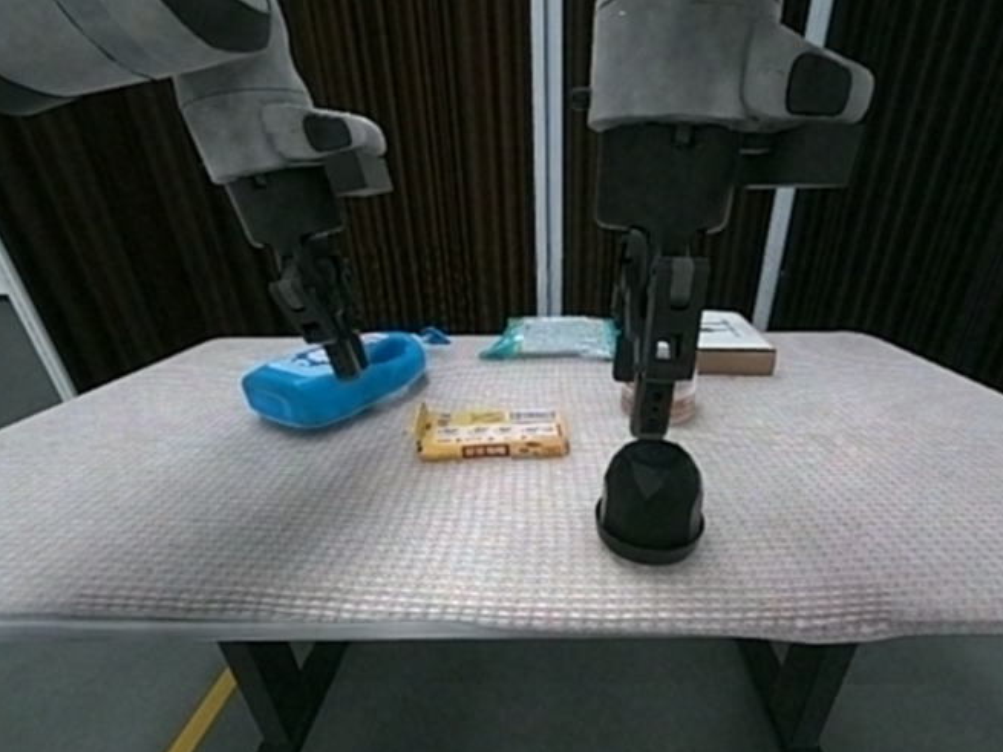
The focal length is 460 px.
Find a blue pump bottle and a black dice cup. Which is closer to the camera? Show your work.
Blue pump bottle: pixel (300, 377), depth ≈ 49.8 cm
Black dice cup: pixel (657, 500), depth ≈ 29.9 cm
Compare the depths: 29.9 < 49.8
Closer to the camera: black dice cup
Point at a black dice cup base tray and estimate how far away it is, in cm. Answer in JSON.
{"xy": [611, 542], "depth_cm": 32.4}
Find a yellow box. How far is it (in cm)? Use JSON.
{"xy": [450, 428], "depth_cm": 47.5}
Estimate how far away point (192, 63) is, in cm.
26.1
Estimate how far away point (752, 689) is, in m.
0.93
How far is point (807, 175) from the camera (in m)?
0.21
